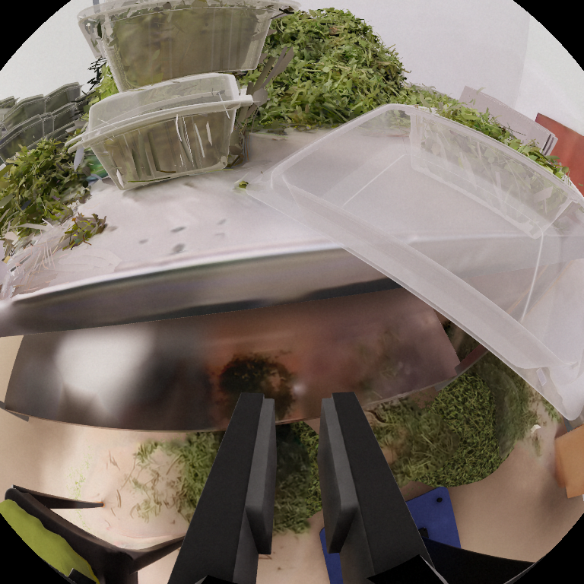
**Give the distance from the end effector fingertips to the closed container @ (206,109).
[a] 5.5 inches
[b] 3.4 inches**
a

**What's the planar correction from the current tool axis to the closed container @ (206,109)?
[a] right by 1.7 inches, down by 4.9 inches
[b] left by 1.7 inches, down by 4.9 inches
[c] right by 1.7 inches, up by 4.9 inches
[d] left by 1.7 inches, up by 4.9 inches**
d

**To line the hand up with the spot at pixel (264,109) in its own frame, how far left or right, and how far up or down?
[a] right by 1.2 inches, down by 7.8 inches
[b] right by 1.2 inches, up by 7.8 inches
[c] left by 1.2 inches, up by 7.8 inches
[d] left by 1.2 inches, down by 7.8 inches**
c

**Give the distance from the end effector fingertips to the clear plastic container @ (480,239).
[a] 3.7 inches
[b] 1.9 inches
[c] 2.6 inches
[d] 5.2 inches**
a

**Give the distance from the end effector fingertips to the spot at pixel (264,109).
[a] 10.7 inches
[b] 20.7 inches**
a

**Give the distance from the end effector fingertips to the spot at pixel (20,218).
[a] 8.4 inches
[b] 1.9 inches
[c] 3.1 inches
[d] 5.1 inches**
a

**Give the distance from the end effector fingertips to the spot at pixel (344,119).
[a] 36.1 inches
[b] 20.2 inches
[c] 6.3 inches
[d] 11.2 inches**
d

